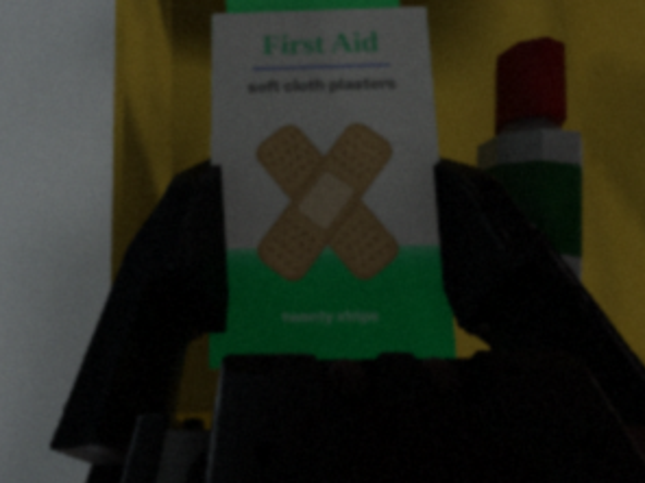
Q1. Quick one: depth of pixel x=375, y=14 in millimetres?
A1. 95mm

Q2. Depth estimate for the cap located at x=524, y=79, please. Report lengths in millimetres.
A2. 133mm

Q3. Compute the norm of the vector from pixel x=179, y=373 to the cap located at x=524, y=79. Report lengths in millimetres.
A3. 154mm

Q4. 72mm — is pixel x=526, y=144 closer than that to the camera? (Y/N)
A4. N

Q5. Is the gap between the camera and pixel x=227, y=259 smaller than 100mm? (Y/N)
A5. Y

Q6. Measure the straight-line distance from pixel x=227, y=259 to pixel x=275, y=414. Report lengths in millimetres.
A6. 62mm

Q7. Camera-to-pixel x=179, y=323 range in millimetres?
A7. 62mm

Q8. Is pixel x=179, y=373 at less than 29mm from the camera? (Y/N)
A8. N

